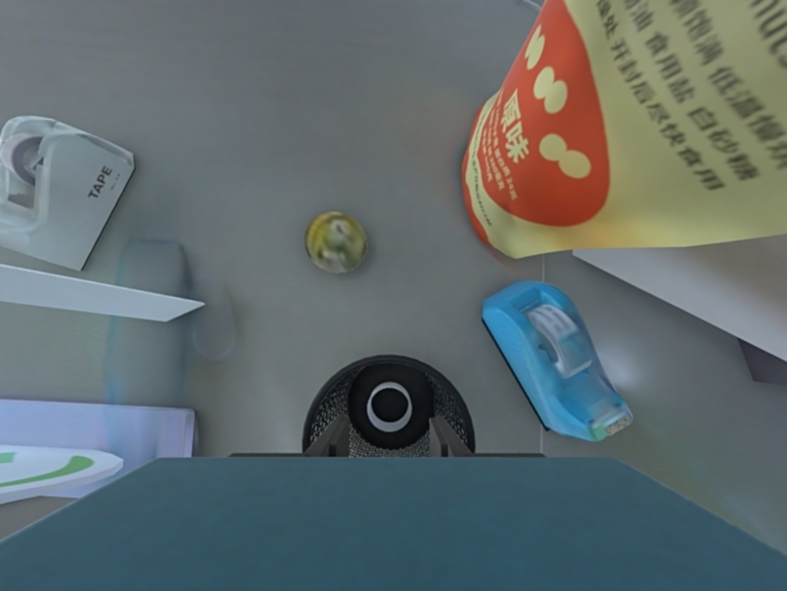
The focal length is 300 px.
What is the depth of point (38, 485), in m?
0.174
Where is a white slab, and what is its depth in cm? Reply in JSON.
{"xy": [34, 288], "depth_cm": 16.4}
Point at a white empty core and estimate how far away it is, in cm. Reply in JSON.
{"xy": [395, 426], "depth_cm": 23.6}
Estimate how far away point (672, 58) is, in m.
0.107
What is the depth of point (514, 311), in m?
0.213
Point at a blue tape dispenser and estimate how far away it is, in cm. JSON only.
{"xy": [573, 408], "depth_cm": 21.0}
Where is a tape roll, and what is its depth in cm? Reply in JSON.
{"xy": [16, 152], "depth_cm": 21.8}
